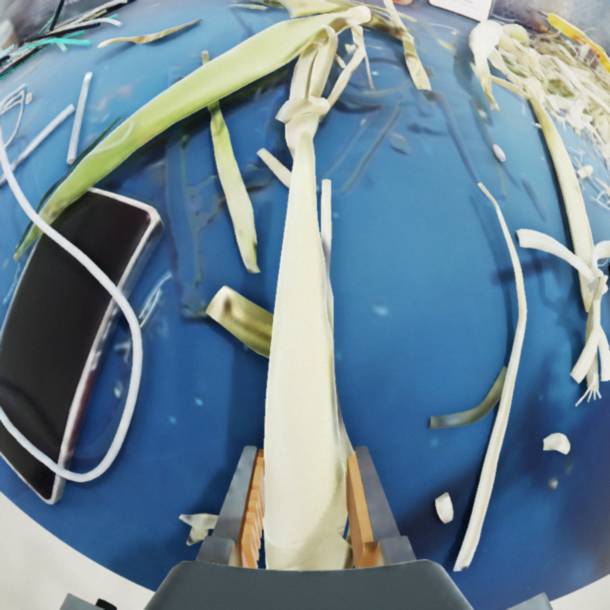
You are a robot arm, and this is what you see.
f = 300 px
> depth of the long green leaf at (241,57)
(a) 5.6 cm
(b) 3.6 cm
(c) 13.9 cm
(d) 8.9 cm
(c) 13.9 cm
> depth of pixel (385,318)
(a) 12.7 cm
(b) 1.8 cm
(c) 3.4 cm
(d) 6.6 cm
(a) 12.7 cm
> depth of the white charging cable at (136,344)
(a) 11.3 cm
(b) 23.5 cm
(a) 11.3 cm
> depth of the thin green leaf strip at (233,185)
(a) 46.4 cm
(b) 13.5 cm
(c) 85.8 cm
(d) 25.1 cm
(b) 13.5 cm
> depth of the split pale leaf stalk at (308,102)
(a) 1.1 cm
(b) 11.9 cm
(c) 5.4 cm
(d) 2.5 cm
(b) 11.9 cm
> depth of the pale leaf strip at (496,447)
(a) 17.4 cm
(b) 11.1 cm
(b) 11.1 cm
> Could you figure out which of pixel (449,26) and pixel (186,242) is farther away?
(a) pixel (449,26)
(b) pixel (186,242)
(a) pixel (449,26)
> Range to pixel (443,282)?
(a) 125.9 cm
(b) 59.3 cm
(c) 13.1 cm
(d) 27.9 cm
(c) 13.1 cm
